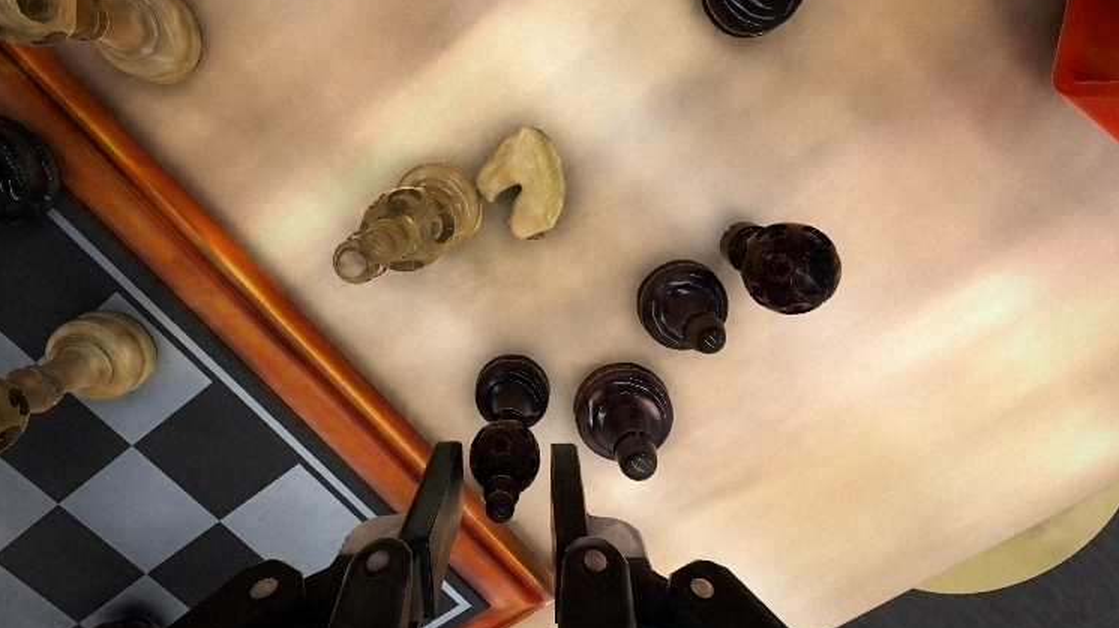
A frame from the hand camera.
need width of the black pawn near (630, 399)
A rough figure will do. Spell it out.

four centimetres

